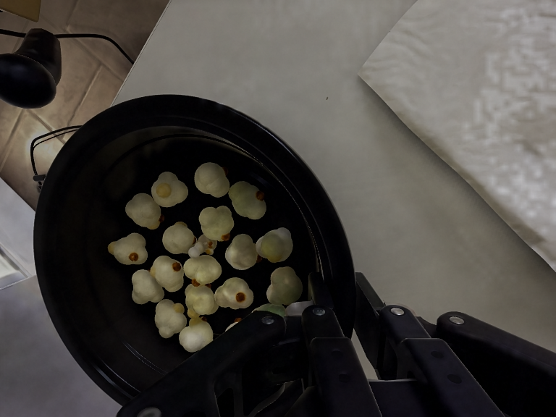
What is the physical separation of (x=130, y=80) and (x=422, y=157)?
0.199 meters

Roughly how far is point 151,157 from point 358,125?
4.92 inches

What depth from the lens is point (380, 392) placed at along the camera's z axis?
0.273ft

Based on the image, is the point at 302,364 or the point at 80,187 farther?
the point at 80,187

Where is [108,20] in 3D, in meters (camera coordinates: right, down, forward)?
(-0.528, -0.587, 1.032)

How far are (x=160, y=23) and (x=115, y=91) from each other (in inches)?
39.31

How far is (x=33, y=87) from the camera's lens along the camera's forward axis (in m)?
0.182

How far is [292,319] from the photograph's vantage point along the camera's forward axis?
0.406 ft

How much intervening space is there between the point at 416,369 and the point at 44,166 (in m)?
1.429

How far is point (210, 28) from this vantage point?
21.0 cm

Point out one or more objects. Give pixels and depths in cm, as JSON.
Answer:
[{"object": "popcorn", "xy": [169, 197], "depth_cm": 19.5}]

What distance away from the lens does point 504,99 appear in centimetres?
17.0

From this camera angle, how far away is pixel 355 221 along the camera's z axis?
0.687 ft

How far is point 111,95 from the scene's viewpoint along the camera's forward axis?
3.534 ft

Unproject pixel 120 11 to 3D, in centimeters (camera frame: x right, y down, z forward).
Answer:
(-48.5, -60.6, 101.8)

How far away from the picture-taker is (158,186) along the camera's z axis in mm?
192

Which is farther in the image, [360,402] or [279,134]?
[279,134]

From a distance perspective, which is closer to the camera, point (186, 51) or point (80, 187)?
point (80, 187)
